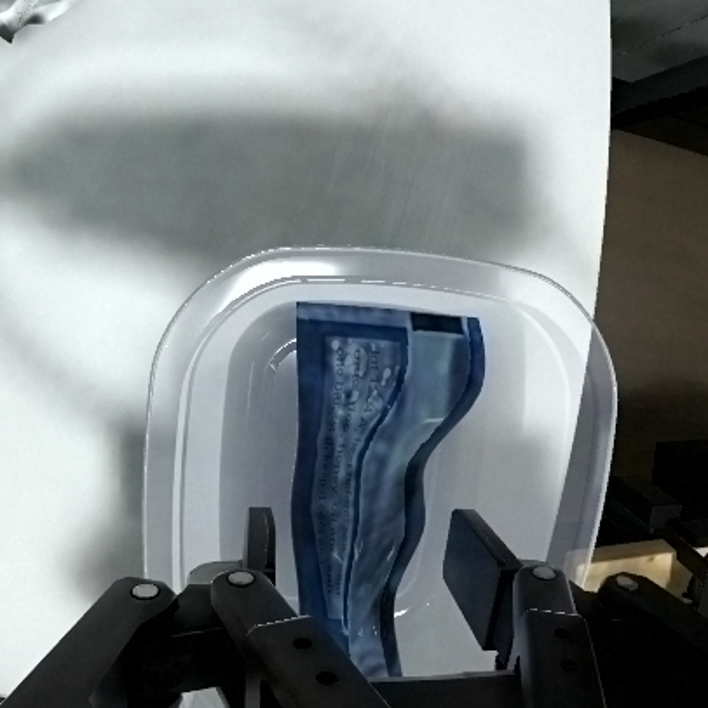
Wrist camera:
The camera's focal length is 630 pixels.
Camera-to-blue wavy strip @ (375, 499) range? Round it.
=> 18 cm.
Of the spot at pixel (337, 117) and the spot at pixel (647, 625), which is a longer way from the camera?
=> The spot at pixel (337, 117).
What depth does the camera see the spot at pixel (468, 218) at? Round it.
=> 21 cm.
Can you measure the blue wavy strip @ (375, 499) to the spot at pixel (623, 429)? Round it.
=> 121 cm.
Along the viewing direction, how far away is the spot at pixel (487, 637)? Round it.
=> 13 cm.
